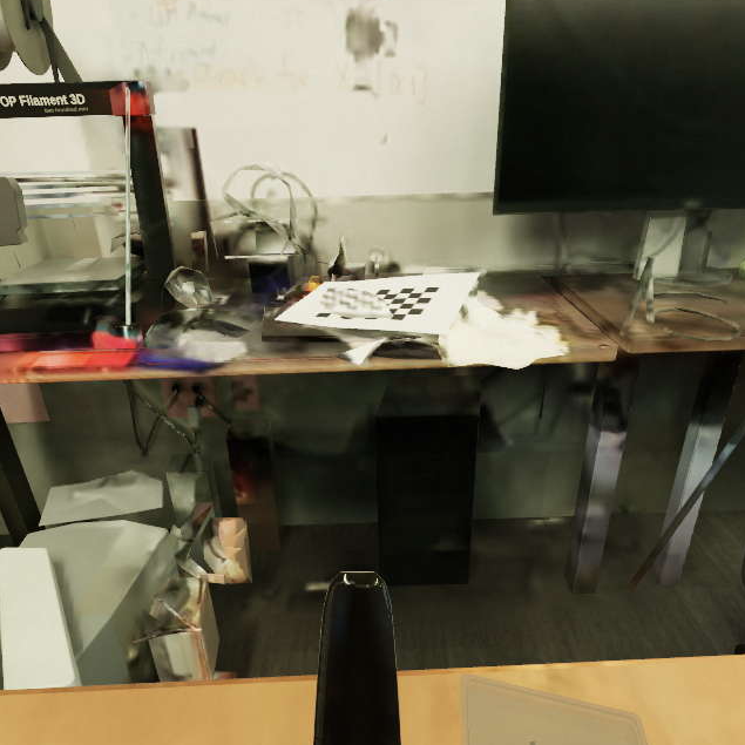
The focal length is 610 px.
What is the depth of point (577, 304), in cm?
128.0
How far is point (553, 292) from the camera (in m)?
1.284
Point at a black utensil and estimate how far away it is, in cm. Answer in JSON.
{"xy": [341, 692], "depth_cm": 9.8}
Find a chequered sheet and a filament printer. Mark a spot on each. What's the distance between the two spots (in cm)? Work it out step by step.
Chequered sheet: pixel (431, 316), depth ≈ 103.1 cm
Filament printer: pixel (18, 306), depth ≈ 102.2 cm
Difference in the image plane ≈ 69.7 cm
Depth difference = 103.1 - 102.2 = 0.9 cm
Straight-line distance = √(difference in the image plane² + depth difference²) = √(69.7² + 0.9²) = 69.7 cm
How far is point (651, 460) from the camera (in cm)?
177.8
